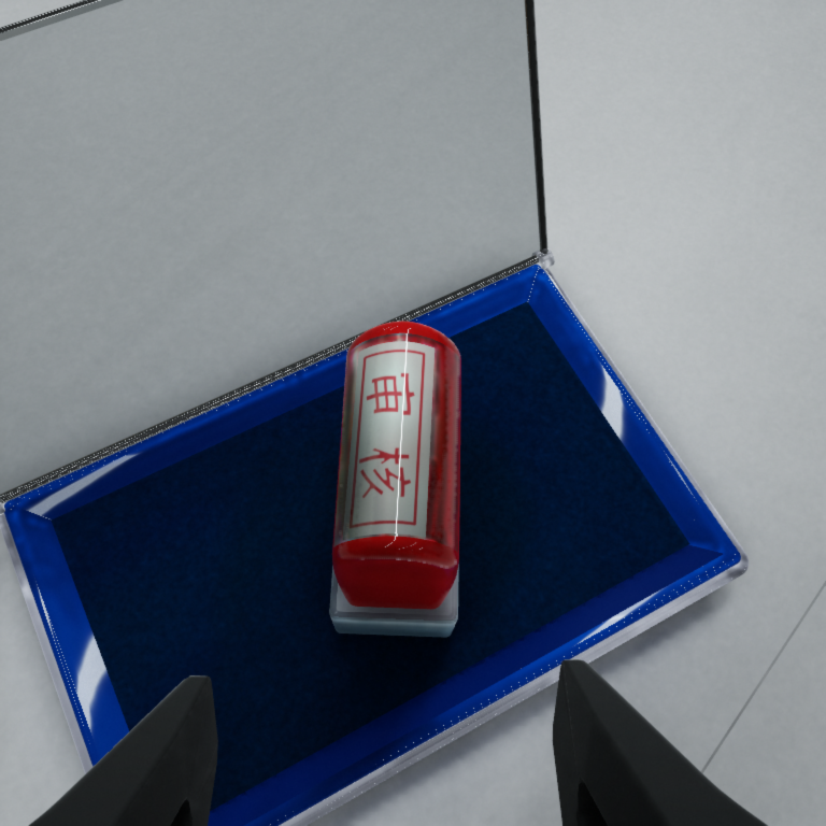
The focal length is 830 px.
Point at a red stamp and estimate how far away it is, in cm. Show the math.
Position in the image: (414, 500)
Endpoints: (337, 476), (460, 480)
Apparent span = sqrt((460 - 337)^2 + (480 - 476)^2) = 123 px
Real span: about 1.9 cm
Depth = focal length * real span / apparent span = 830 * 1.9 / 123 = 12.8 cm
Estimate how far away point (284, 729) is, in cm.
15.9
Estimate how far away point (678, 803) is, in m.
0.07
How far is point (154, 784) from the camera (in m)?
0.08
